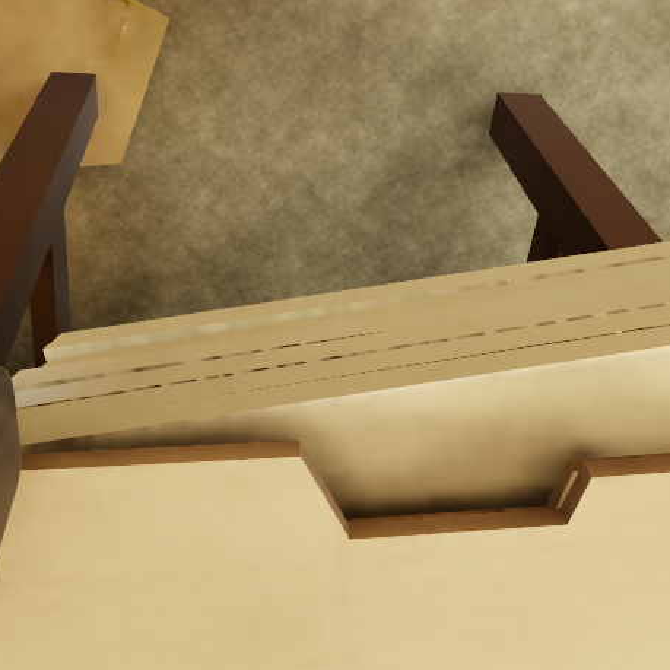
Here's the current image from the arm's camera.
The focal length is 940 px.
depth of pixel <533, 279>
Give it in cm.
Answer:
The depth is 14.3 cm.
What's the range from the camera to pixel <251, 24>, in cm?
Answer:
Somewhere near 81.3 cm.
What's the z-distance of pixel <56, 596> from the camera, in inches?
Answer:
4.4 in from the camera.
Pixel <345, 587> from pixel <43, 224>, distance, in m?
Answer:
Straight line: 0.530 m.
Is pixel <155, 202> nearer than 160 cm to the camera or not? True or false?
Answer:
true
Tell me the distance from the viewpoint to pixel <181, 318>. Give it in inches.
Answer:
Close to 5.7 in.
